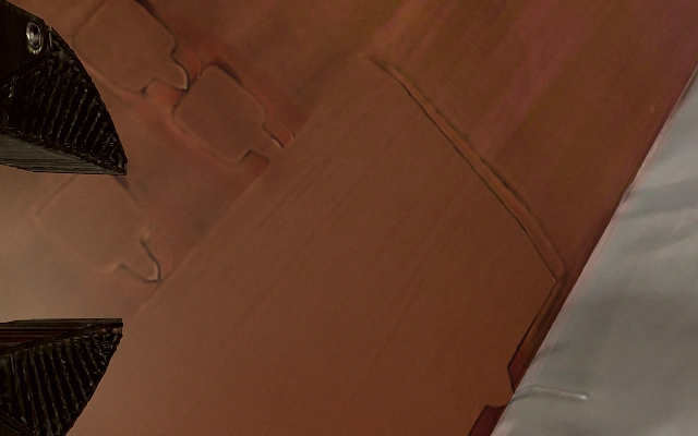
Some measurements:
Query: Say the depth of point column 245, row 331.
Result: The camera is 355 millimetres from point column 245, row 331.
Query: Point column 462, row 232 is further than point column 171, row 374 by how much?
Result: by 119 millimetres
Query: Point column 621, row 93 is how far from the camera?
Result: Roughly 562 millimetres from the viewpoint.
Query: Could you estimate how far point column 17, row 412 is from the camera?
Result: The camera is 142 millimetres from point column 17, row 412.
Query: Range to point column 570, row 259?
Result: 518 millimetres.
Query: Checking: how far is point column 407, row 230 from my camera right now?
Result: The camera is 422 millimetres from point column 407, row 230.
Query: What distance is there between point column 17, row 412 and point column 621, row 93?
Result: Just about 517 millimetres.
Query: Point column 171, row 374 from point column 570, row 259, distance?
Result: About 304 millimetres apart.
